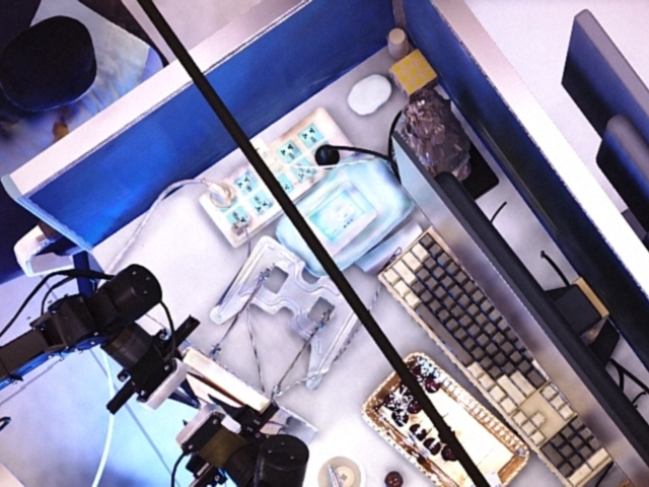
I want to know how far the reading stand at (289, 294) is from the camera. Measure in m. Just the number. 2.75
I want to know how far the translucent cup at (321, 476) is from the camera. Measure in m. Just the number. 2.73
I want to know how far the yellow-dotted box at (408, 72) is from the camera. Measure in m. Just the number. 2.77
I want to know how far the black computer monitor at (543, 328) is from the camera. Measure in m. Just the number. 2.23
